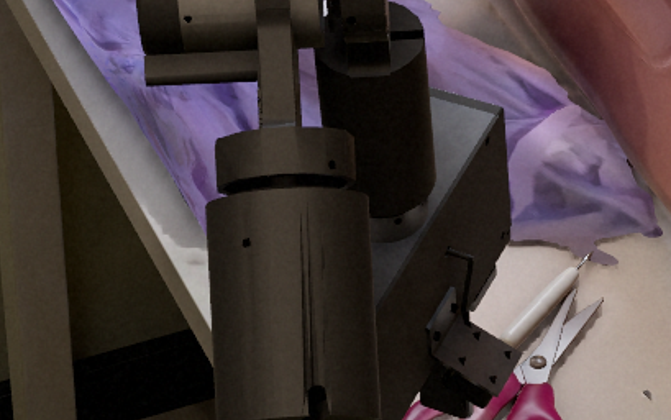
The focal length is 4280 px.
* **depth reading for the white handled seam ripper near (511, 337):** 7 ft
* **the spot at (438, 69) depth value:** 8 ft
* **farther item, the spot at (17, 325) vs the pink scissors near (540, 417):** the spot at (17, 325)
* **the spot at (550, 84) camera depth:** 8 ft
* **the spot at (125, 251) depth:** 11 ft
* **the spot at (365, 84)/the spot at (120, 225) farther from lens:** the spot at (120, 225)
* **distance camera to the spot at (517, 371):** 7 ft
